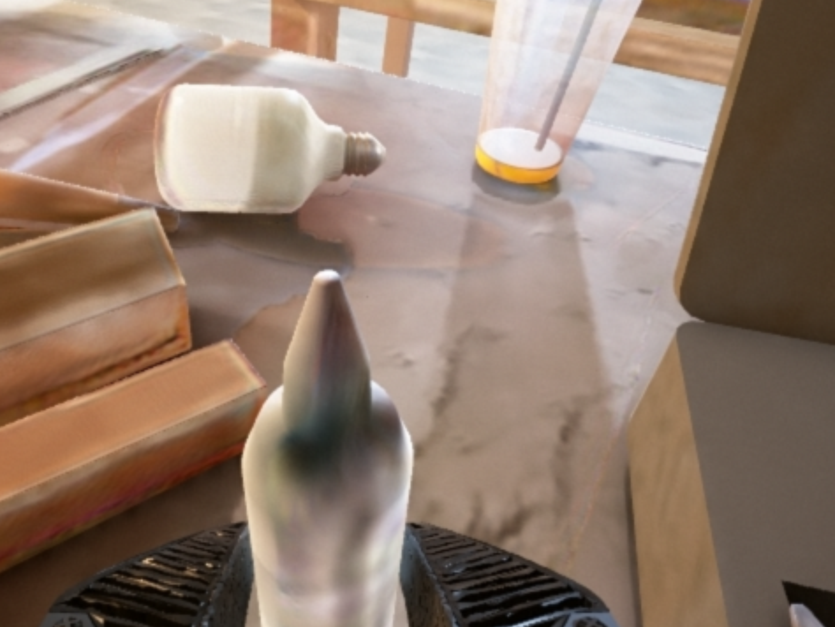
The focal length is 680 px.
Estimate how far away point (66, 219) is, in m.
0.38
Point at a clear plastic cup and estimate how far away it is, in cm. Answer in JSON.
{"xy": [536, 32], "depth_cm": 40.0}
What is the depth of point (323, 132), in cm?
39.3
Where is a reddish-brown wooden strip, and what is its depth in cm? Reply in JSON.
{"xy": [7, 490], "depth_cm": 21.7}
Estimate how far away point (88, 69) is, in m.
0.57
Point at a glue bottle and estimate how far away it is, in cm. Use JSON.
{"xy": [335, 557], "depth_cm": 12.1}
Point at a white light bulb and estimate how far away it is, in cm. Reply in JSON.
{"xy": [231, 141], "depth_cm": 36.9}
